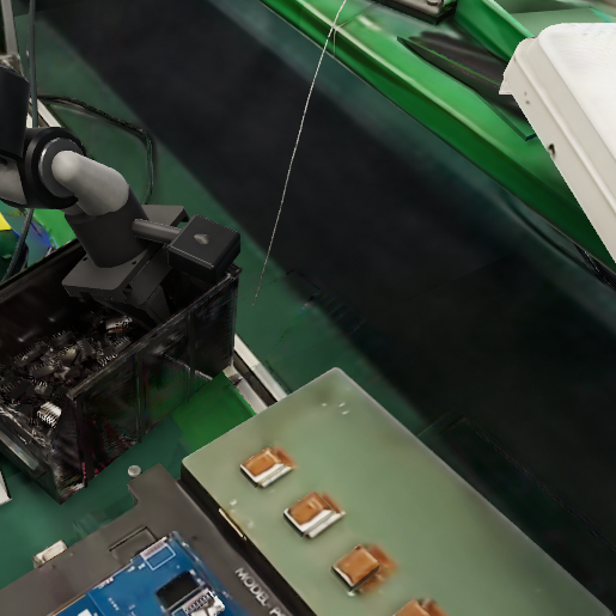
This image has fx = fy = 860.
(1) Give the depth of point [32, 80] relative to the camera.
a) 32.5 cm b) 20.2 cm c) 52.2 cm d) 84.0 cm
Solution: d
(2) From this vantage point, how far off is the black parts bin at [96, 419]?
a) 66.7 cm b) 33.6 cm c) 23.8 cm d) 47.3 cm
Solution: a
(3) Say the depth of point [593, 18].
a) 124.1 cm b) 58.8 cm
Solution: b
(4) How far are the black parts bin at [96, 419] and the cable at [30, 42] from each other?
a) 141.1 cm b) 75.7 cm c) 40.6 cm
Solution: c
